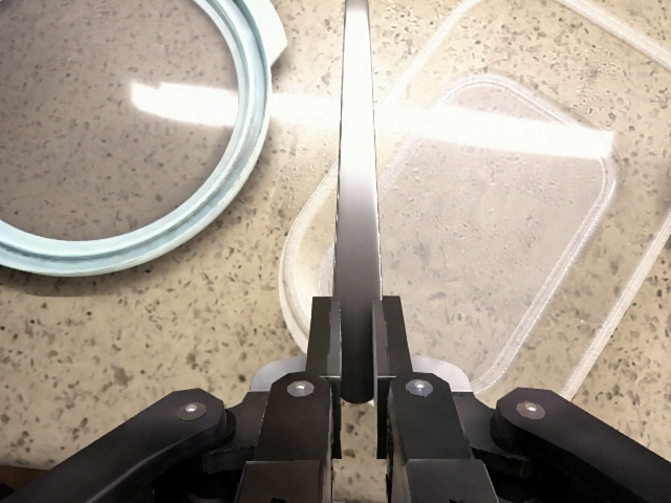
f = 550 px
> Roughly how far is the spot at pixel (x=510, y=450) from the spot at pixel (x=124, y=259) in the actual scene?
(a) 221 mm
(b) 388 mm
a
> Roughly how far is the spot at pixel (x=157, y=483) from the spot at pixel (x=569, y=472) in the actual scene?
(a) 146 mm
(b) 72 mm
b
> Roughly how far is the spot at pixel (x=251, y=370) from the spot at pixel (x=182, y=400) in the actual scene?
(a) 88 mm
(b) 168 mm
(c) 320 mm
b
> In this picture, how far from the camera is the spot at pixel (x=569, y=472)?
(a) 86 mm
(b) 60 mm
a
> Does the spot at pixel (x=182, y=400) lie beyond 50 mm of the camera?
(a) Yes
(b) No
a
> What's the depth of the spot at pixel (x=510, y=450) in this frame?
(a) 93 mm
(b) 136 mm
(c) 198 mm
a
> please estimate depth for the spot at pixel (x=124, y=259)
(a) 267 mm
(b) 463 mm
a
